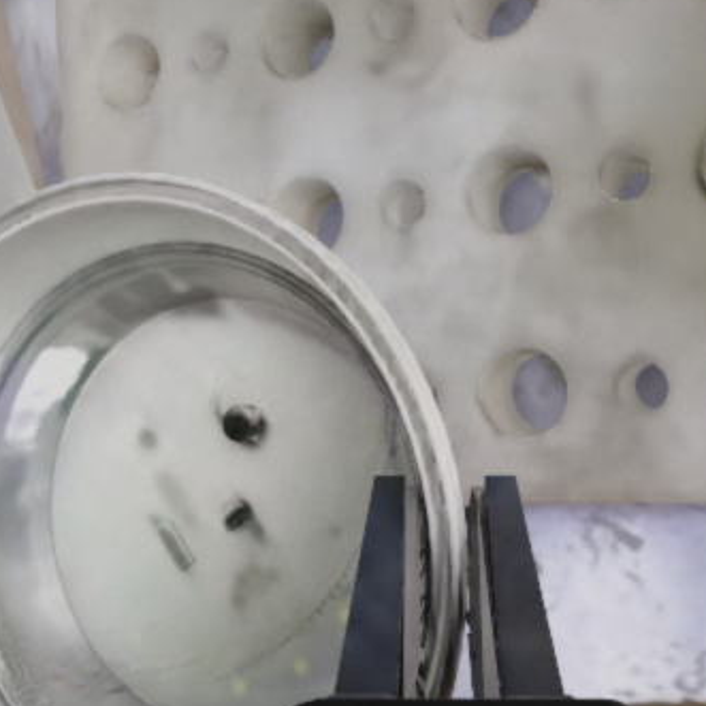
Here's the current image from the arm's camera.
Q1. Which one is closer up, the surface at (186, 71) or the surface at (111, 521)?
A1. The surface at (111, 521).

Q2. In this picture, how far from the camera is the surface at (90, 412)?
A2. 0.20 m.

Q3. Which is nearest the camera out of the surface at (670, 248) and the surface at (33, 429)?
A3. The surface at (33, 429).

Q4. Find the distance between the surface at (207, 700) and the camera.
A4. 0.18 m.

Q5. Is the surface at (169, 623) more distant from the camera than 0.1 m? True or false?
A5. True.

